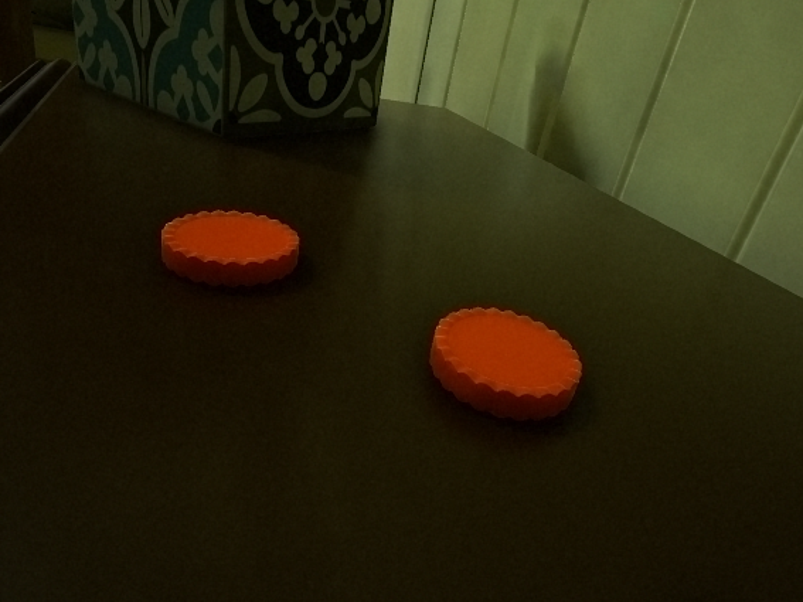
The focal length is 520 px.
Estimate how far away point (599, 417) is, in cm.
10.8
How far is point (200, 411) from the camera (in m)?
0.087
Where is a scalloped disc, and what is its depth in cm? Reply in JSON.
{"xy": [516, 361], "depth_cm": 10.8}
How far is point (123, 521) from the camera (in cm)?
6.7
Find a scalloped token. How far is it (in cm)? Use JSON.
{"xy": [228, 262], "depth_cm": 11.9}
